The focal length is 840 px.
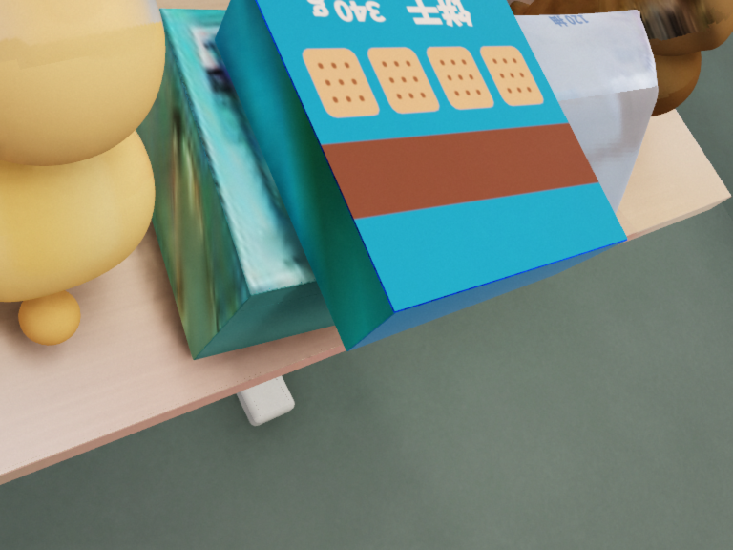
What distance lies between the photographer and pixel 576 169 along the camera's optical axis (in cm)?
41.0

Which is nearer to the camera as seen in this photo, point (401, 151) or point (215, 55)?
point (401, 151)

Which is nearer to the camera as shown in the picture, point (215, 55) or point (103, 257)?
point (103, 257)

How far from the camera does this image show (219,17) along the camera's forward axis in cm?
40.8

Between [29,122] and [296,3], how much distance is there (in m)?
0.149

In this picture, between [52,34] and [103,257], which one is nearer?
[52,34]

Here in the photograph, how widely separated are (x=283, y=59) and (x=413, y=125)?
0.207 feet

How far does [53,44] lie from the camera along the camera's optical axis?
9.79 inches

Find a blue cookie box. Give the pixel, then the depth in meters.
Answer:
[372, 170], 0.348 meters

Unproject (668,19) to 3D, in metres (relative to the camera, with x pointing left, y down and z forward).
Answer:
(-0.196, -0.166, 0.547)

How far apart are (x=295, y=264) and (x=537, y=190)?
0.118 metres

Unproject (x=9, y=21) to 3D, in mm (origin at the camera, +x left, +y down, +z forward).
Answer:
(103, -73, 242)

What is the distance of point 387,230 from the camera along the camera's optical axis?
13.33 inches

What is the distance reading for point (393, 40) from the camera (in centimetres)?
38.7

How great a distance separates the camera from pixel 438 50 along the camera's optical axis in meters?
0.399

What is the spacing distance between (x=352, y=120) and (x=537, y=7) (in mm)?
346

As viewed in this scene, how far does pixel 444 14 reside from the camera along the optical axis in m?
0.412

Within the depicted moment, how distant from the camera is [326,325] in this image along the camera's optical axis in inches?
18.20
